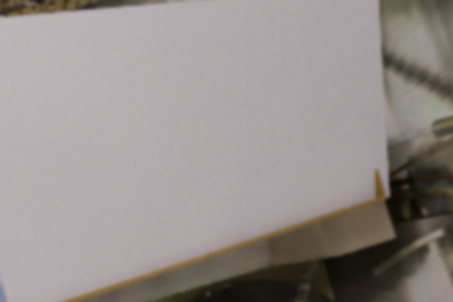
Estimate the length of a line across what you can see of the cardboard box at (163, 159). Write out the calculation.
Real size ≈ 16.9 cm
Edge pixels: (150, 4), (173, 269)
Size in the image = sqrt((173 - 150)^2 + (269 - 4)^2) = 266 px
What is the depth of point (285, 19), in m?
0.42
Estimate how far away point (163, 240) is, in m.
0.40
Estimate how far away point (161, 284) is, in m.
0.63
